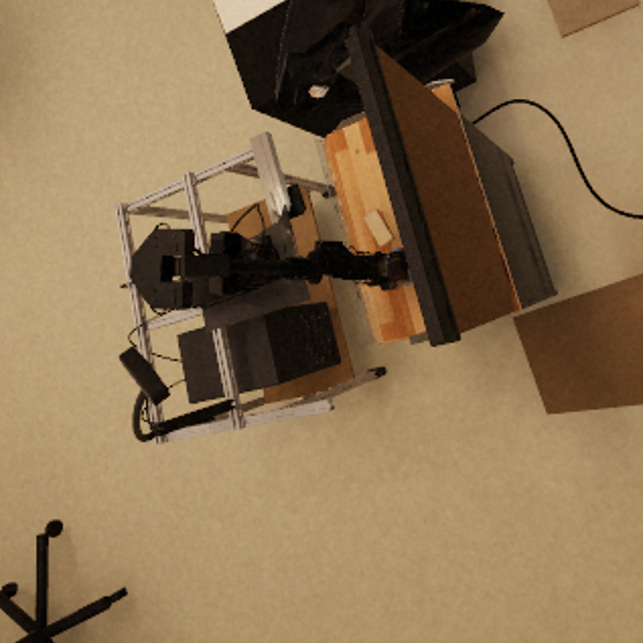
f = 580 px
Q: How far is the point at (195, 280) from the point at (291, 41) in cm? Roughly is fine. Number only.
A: 50
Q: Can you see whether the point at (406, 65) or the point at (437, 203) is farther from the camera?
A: point at (406, 65)
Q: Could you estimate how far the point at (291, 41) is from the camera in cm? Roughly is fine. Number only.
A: 104
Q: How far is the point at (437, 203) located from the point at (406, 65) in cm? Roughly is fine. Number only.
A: 63
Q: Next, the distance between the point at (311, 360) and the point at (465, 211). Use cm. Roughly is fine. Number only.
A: 67
